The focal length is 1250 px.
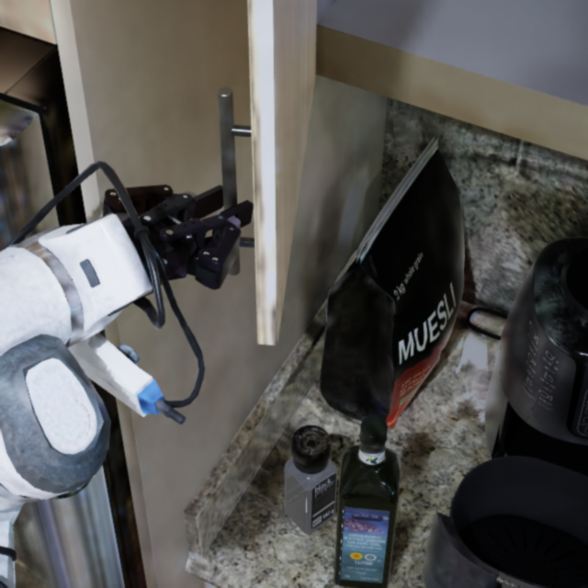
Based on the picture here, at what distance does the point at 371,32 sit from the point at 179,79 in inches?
11.41

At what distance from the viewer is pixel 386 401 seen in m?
1.777

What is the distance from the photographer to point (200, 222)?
3.386 feet

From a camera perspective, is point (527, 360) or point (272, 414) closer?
point (527, 360)

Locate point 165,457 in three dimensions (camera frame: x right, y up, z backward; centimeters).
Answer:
(-15.1, -19.3, -147.4)

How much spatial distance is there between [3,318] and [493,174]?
3.430 feet

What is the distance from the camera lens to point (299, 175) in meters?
1.273

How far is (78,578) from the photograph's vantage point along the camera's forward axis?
1479mm

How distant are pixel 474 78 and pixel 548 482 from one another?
575 mm

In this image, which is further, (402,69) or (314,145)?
(314,145)

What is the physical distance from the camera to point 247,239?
43.90 inches

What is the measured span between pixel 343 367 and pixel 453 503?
31.5cm

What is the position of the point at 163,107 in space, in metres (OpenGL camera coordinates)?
(-0.121, 0.174, -1.161)

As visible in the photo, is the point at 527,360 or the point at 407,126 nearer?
the point at 527,360

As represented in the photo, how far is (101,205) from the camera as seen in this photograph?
111.7cm

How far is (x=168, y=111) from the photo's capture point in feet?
3.849

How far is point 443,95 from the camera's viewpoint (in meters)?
1.362
